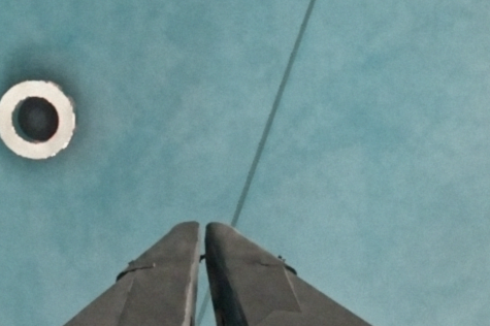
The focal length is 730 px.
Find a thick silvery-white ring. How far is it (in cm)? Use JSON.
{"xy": [11, 125], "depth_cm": 23.2}
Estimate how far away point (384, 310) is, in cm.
25.5
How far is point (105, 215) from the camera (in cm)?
24.8
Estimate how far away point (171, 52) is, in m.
0.24
